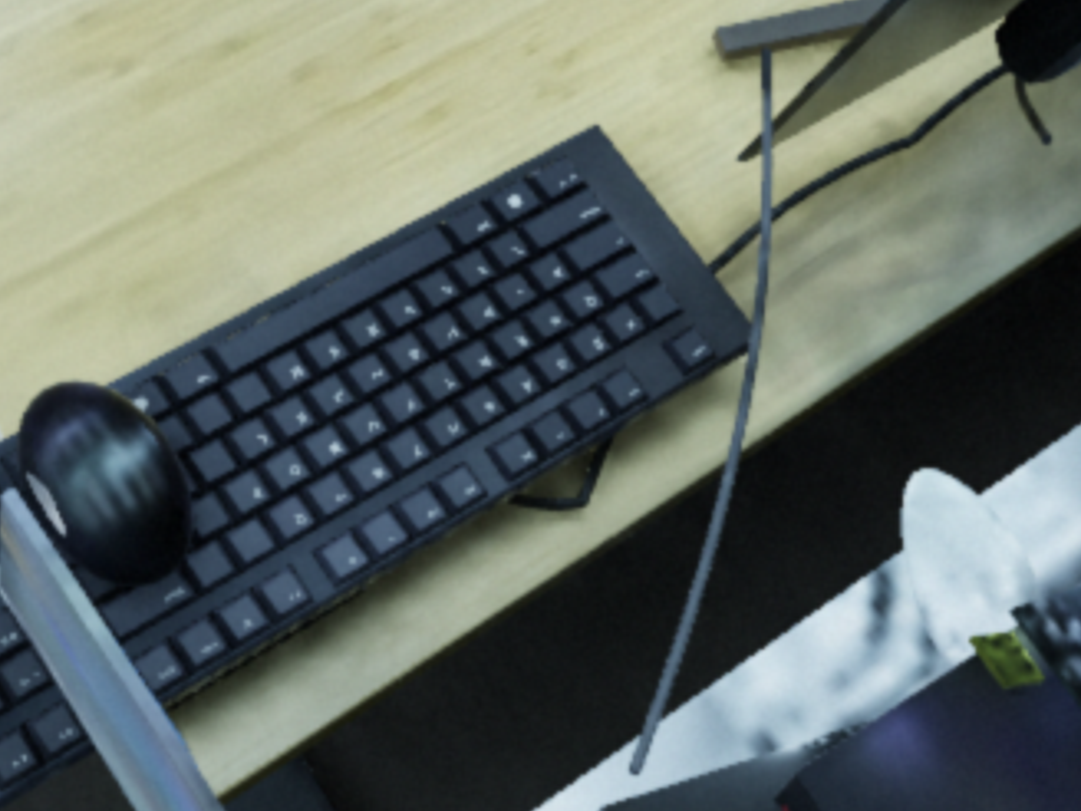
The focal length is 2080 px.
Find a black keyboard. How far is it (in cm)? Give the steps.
Location: (321, 403)
Edge pixels: (306, 279), (458, 527)
Apparent span = sqrt((458 - 306)^2 + (527 - 279)^2) = 291 px
Physical span ≈ 13.1 cm
Distance = focal length * physical span / apparent span = 2080 * 13.1 / 291 = 93.6 cm
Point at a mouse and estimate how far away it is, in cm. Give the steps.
Location: (90, 436)
Edge pixels: (54, 383), (154, 583)
Apparent span = sqrt((154 - 54)^2 + (583 - 383)^2) = 224 px
Physical span ≈ 9.2 cm
Distance = focal length * physical span / apparent span = 2080 * 9.2 / 224 = 85.4 cm
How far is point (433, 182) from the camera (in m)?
1.024
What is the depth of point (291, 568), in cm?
84.9
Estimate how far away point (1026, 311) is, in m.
1.927
